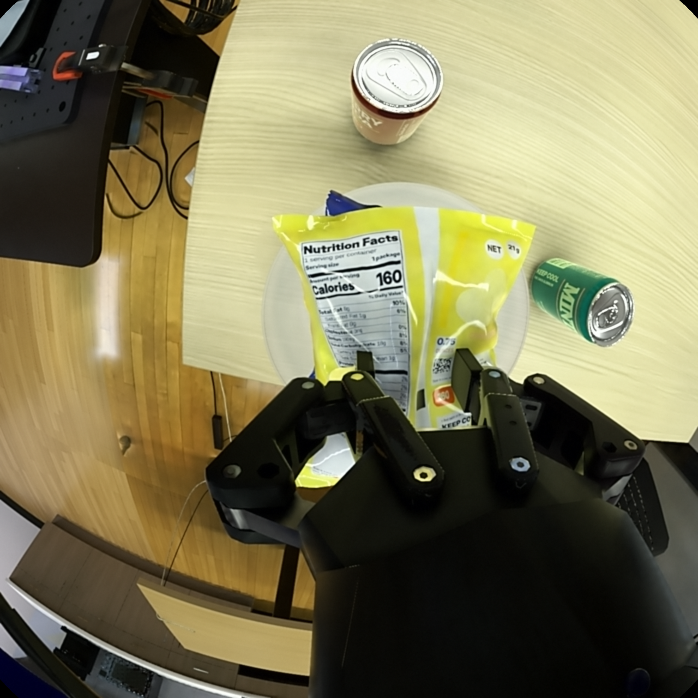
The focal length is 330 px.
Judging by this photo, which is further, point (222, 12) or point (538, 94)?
point (222, 12)

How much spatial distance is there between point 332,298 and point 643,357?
17.91 inches

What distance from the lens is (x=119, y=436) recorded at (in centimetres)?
136.0

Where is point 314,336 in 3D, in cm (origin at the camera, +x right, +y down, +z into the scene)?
(-1.8, -0.7, 17.6)

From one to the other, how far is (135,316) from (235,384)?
484mm

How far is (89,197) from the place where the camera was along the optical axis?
0.719 ft

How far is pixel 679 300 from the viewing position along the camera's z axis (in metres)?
0.29

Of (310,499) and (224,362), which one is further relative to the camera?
(310,499)

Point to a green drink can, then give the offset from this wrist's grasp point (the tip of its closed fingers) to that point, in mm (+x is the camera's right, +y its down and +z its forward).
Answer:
(602, 316), offset (168, -29, 36)

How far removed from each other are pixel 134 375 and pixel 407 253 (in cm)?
142.1

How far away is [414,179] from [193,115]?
3.194 ft

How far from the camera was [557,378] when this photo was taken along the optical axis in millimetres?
344

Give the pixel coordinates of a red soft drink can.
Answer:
(405,98)

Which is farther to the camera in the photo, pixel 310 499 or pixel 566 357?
pixel 310 499

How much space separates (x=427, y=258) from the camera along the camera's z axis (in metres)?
0.14

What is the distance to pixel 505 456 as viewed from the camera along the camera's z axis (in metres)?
0.07

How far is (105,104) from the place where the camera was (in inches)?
7.20

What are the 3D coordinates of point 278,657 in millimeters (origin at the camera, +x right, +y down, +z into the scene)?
(-284, 1251, 906)

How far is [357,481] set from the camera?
0.08m
